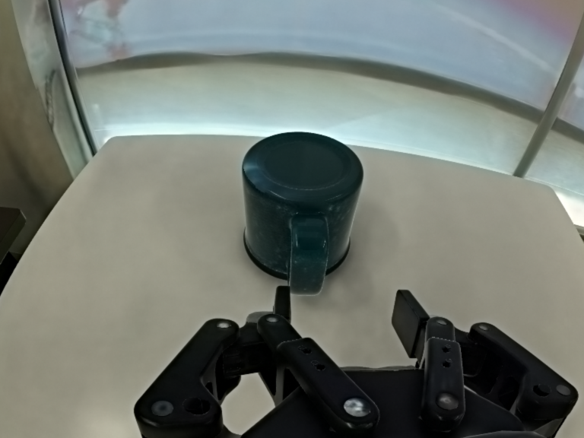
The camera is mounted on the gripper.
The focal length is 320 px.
Q1. wondering how long the dark teal mug is
Measure in m.
A1. 0.130 m.

Q2. Find the true width of the dark teal mug. Measure in m.
A2. 0.088 m.

